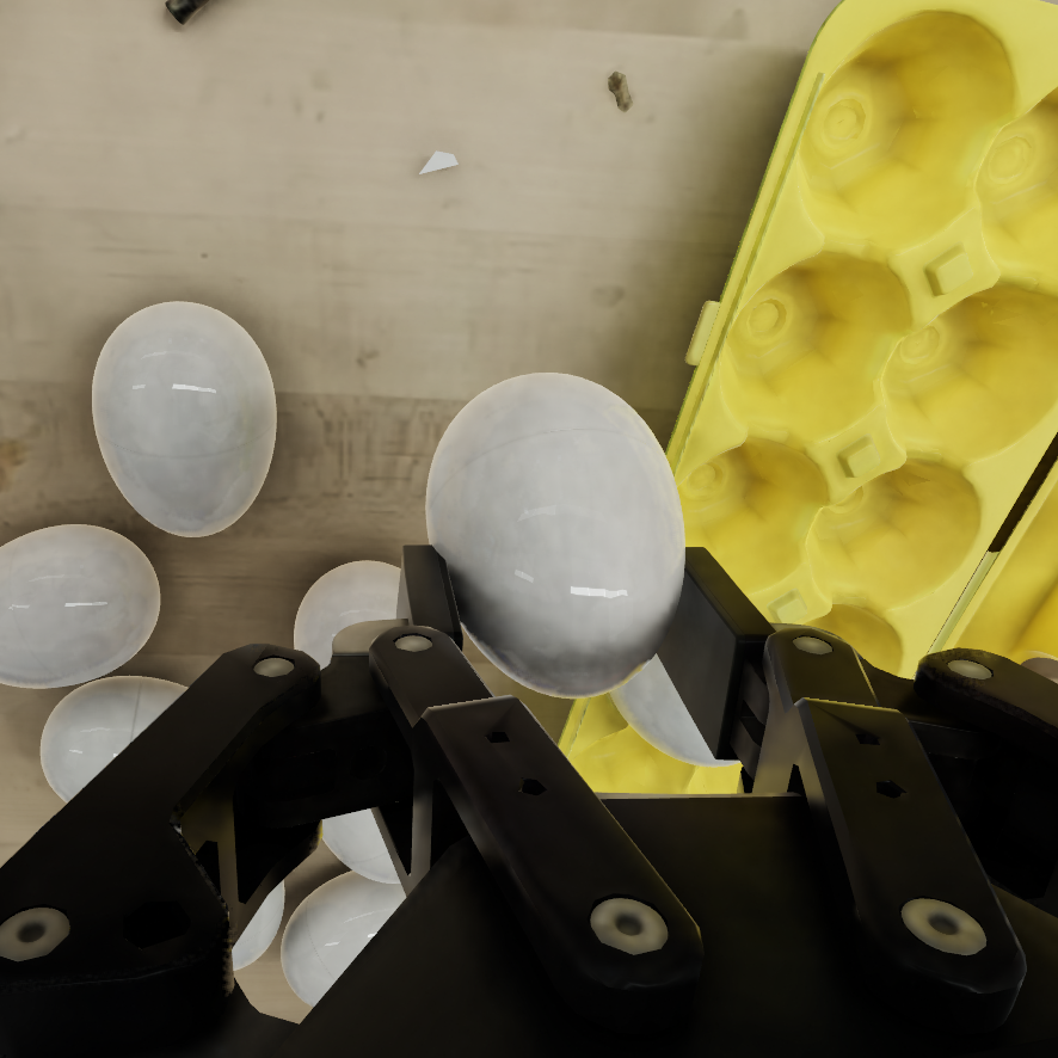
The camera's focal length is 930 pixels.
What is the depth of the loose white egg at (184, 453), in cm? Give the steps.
Actual span ≈ 5.8 cm
Opposite edges: (184, 302), (184, 536)
Span in pixels = 536 - 302 = 234 px
Depth = focal length × actual span / span in pixels = 930 × 5.8 / 234 = 23.1 cm
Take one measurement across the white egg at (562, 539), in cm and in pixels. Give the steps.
Actual span ≈ 5.6 cm
Opposite edges: (501, 382), (620, 686)
Span in pixels = √((620 - 501)² + (686 - 382)²) = 326 px
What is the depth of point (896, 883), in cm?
7.8
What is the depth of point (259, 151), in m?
0.23
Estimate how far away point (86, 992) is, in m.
0.07
